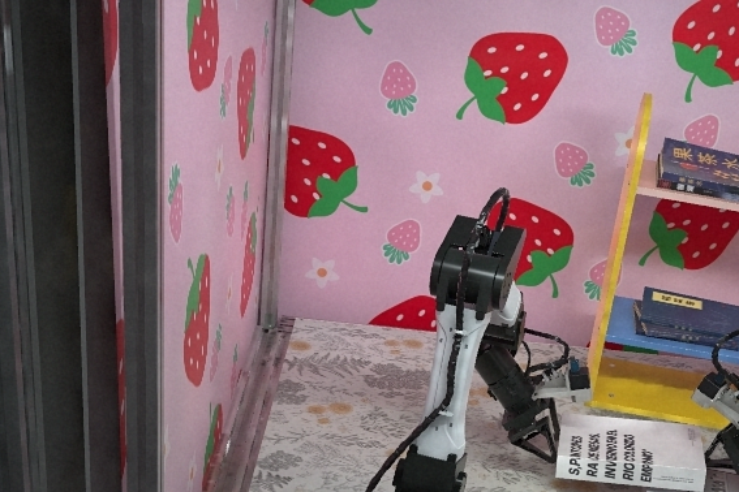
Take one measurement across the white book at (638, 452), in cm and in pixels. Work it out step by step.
Real size ≈ 21.8 cm
Endpoints: (559, 444), (704, 459)
Size in the image = √((704 − 559)² + (459 − 444)²) = 146 px
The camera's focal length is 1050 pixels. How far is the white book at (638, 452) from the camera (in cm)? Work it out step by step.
Distance from the camera = focal length × real size ÷ size in the image = 1050 × 21.8 ÷ 146 = 156.8 cm
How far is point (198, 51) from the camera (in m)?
1.19
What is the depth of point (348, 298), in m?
2.07
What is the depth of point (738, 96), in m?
1.94
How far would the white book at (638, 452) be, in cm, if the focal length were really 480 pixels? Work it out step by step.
Distance from the camera = focal length × real size ÷ size in the image = 480 × 21.8 ÷ 146 = 71.7 cm
